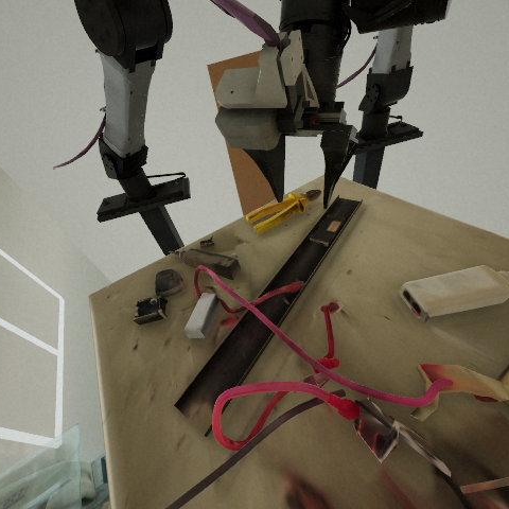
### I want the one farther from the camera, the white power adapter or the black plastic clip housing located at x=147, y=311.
The black plastic clip housing.

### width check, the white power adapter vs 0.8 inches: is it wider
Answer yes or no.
Yes.

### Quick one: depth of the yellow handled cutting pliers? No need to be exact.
About 19 inches.

